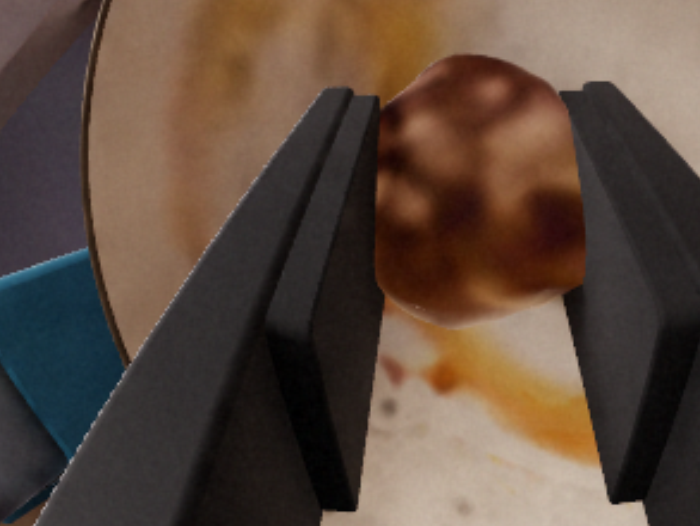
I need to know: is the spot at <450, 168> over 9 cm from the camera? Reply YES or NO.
NO
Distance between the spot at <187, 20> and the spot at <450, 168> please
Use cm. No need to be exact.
6 cm
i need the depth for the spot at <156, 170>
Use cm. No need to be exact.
10 cm
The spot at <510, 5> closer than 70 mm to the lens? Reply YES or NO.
NO
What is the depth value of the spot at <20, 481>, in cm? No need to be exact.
31 cm
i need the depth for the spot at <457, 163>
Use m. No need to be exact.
0.06 m
